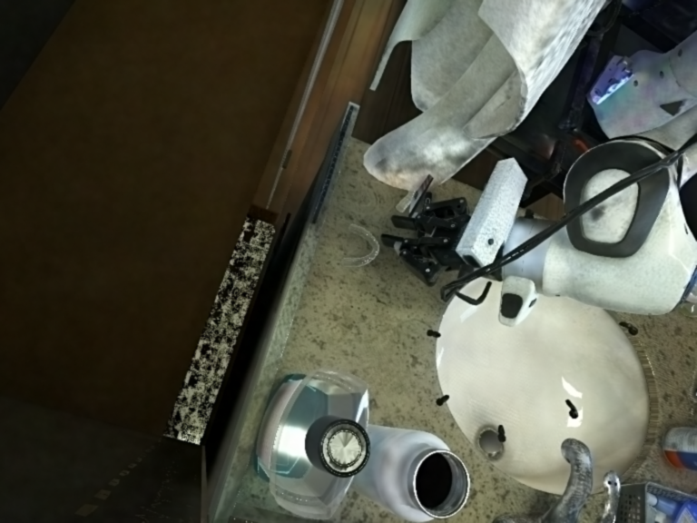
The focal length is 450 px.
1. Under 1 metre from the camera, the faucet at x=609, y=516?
yep
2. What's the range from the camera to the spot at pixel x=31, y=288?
1.280 metres
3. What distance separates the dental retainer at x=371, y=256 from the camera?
0.669 metres
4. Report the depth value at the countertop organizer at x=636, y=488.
0.655 metres
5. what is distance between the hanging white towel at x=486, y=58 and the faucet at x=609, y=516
0.554 metres
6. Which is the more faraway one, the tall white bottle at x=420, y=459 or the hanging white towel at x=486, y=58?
the tall white bottle
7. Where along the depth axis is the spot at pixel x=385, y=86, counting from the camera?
1.929 metres
